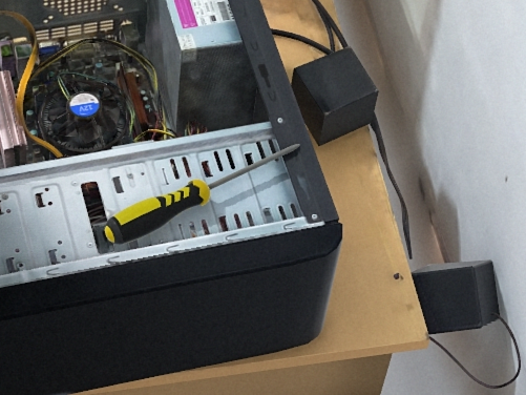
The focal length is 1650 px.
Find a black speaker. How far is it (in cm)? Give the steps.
Pixel: (333, 84)
Endpoints: (319, 57), (352, 131)
Size in pixels = √((352 - 319)² + (131 - 57)²) = 81 px
Physical size ≈ 8.8 cm
Distance from the camera = focal length · physical size / size in pixels = 1650 · 8.8 / 81 = 179.3 cm
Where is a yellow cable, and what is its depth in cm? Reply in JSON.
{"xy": [34, 139], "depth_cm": 167.6}
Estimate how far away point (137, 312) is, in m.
1.495
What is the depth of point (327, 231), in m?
1.526
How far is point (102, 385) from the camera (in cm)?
158.2
